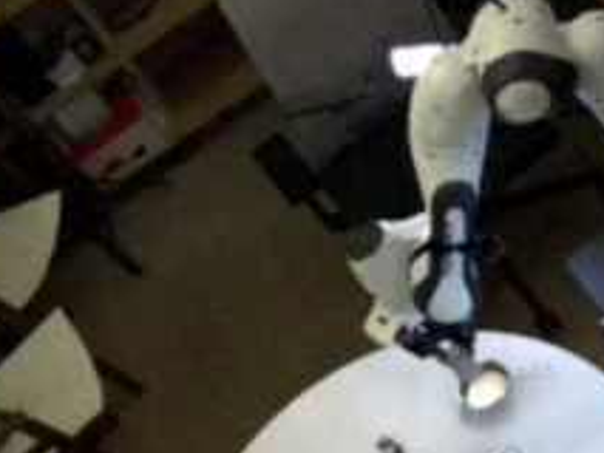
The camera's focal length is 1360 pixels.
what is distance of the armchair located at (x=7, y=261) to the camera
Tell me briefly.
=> About 3.87 m from the camera.
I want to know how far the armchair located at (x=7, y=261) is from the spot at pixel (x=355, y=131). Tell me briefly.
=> The distance is about 1.68 m.
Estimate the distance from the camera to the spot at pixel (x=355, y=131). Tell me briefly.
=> Roughly 2.49 m.
